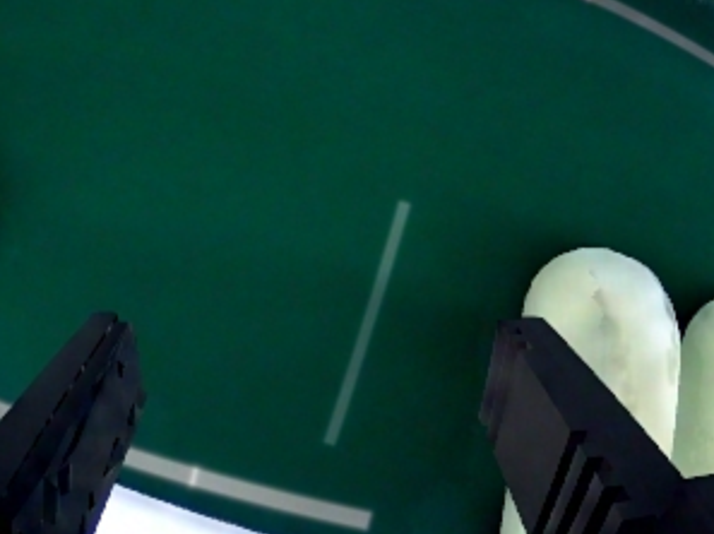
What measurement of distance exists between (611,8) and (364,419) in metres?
0.164

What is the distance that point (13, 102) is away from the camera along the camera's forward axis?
0.140 m

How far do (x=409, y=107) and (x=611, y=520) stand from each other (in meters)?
0.131

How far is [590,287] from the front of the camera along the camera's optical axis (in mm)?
111

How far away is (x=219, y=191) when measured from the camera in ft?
0.464

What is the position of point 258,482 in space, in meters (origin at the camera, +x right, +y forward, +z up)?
(-0.025, 0.130, -0.056)

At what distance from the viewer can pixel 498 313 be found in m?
0.144

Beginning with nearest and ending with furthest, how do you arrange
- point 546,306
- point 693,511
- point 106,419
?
1. point 693,511
2. point 106,419
3. point 546,306

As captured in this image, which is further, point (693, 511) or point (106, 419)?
point (106, 419)

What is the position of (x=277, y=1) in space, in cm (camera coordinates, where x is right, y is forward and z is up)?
(-2.3, 15.3, 8.3)

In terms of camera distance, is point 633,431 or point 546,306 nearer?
point 633,431

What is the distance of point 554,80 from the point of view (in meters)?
0.157

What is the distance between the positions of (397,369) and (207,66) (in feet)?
0.335

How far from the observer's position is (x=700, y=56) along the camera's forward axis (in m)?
0.168

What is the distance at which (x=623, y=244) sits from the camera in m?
0.151

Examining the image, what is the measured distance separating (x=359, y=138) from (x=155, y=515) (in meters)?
0.117

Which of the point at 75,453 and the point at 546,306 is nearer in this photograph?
the point at 75,453

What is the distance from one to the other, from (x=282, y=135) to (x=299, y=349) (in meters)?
0.059

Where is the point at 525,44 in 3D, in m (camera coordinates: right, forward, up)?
(0.055, 0.158, 0.072)

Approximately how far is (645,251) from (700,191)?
0.036m

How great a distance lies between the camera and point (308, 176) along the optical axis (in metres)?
0.144

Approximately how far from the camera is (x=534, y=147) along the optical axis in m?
0.153

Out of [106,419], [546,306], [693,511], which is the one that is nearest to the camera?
[693,511]
